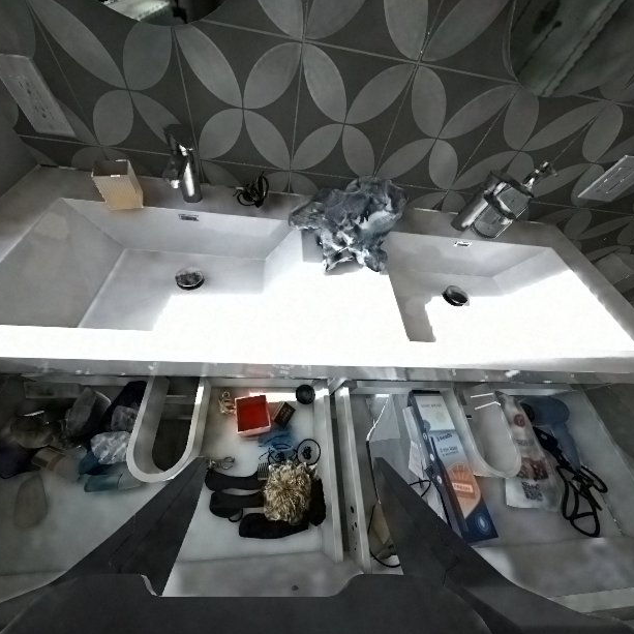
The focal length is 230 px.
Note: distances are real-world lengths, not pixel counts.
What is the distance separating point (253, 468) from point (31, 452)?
1.458 feet

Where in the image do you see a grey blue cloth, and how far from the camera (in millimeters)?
[364, 225], 503 millimeters

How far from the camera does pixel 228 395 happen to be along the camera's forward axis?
56.9 cm

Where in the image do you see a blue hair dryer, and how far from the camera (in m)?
(542, 413), 0.681 m

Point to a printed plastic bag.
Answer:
(536, 460)

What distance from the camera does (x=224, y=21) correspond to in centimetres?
37.7

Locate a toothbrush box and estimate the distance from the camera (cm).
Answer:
(449, 471), 54.9 cm

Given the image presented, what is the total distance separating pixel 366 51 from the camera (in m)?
0.433

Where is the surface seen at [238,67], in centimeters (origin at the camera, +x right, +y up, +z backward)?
(-15.5, 47.7, -42.6)

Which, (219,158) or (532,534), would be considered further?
(532,534)

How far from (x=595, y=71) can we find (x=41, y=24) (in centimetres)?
100.7

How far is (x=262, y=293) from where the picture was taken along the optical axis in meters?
0.601

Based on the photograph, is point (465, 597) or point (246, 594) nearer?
point (465, 597)

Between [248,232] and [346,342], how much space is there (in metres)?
0.393

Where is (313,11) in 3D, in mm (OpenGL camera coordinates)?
(-10, 514, -385)

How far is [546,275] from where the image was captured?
74.1cm

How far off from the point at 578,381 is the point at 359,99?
2.550 ft

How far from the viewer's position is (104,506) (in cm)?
43.1

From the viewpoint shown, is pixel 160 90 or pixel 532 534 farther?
pixel 532 534

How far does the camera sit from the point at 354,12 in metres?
0.393

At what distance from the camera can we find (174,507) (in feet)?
0.294

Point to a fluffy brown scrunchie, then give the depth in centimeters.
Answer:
[290, 499], 47.5 centimeters
